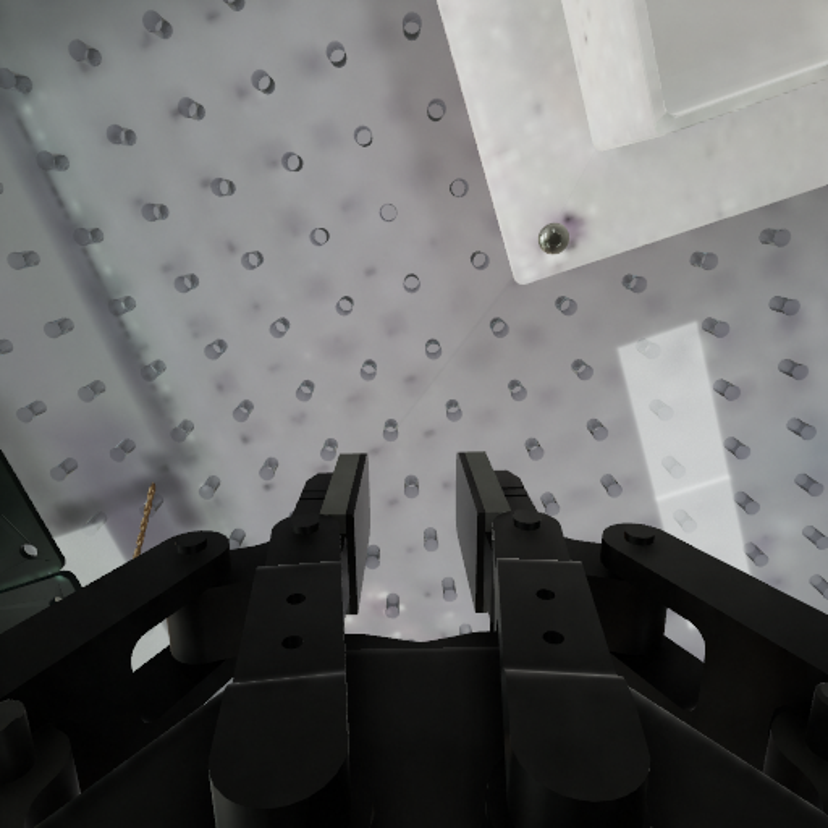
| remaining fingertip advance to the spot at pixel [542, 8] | 0.076 m |
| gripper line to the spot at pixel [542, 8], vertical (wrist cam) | Up 0.126 m |
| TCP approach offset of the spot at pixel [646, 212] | 0.078 m |
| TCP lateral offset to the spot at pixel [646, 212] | Right 0.078 m |
